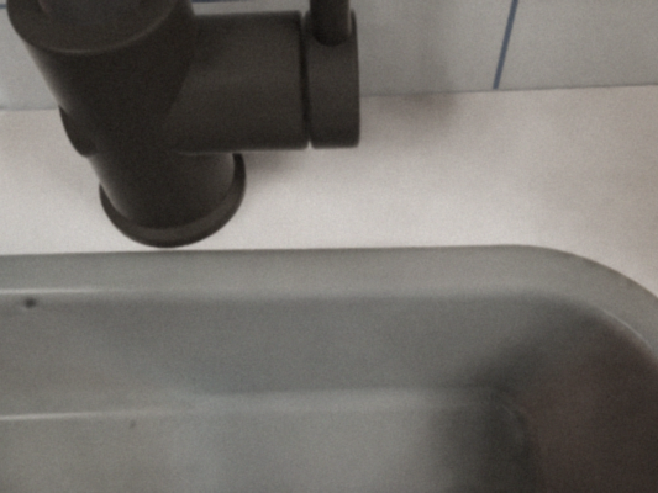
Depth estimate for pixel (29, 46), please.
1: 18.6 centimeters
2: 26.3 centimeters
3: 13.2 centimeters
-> 3
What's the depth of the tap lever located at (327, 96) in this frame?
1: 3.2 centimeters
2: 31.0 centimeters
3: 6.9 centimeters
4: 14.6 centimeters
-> 4
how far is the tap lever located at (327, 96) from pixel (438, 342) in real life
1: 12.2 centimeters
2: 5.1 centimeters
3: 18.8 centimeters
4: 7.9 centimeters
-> 4
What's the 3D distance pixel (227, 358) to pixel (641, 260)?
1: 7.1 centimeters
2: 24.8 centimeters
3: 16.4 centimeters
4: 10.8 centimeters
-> 4
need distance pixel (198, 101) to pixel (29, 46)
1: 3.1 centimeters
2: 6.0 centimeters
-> 1
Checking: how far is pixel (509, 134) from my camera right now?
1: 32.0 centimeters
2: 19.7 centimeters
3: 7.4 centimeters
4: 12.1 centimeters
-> 2
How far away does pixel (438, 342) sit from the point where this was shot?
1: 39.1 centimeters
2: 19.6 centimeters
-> 2
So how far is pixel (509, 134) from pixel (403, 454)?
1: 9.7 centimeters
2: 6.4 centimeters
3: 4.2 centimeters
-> 1
